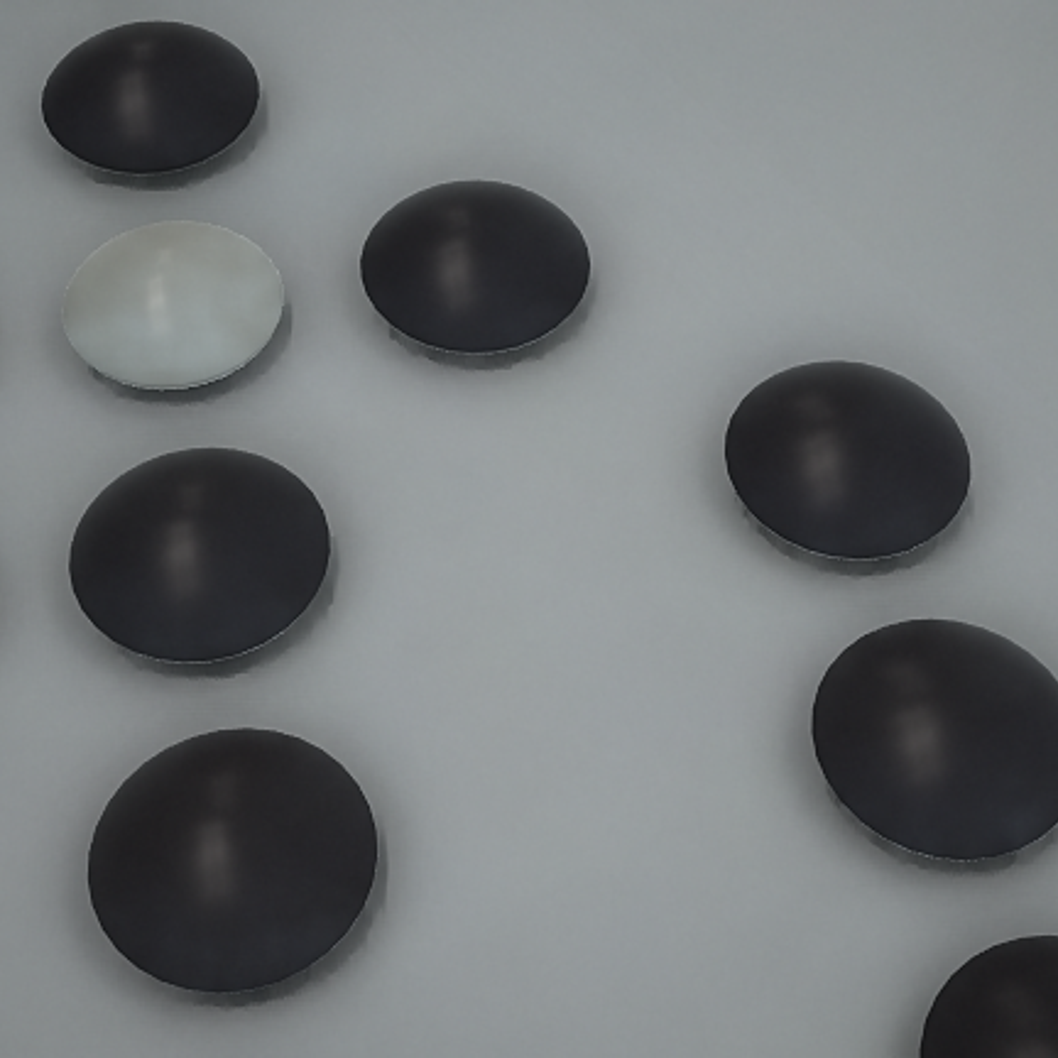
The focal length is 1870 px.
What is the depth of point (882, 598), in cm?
13.5
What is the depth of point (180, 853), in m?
0.115
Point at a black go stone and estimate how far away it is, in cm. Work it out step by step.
Pixel: (273, 873)
Edges: (88, 875), (377, 846)
Apparent size = sqrt((377 - 88)**2 + (875 - 846)**2) = 290 px
True size ~ 1.8 cm
Distance = focal length * true size / apparent size = 1870 * 1.8 / 290 = 11.6 cm
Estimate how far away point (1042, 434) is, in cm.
14.4
